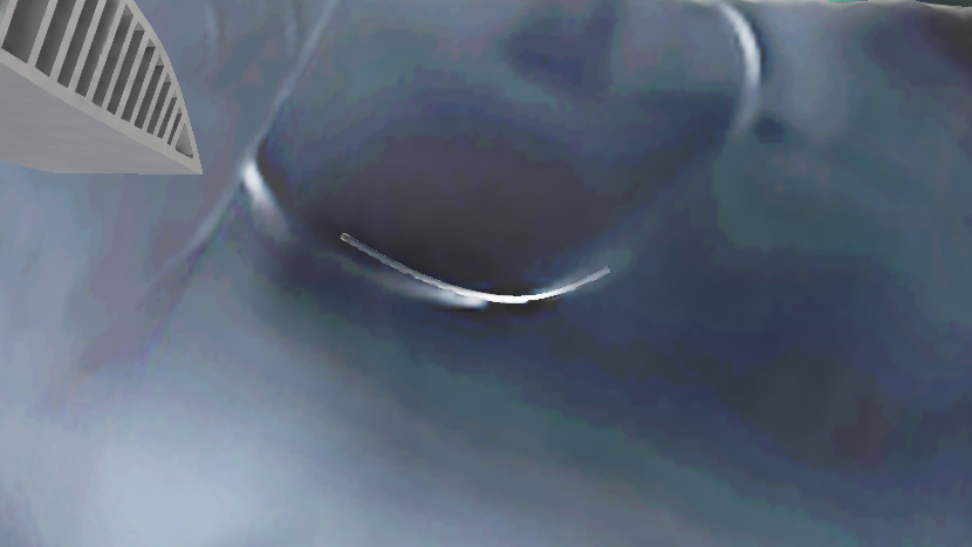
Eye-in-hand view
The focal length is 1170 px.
Is the spot at pixel [61, 287] left or right of the gripper, and by how much, in cm? No need to be exact. Count right as positive.
-4
How far ahead along the tool axis is the spot at pixel [887, 540] from the TCP, in cm? No need to be exact.
2
What planar nudge makes the fingers point straight at the spot at pixel [887, 540], in cm? No need to be exact. Count right and down as positive.
[+12, +2]
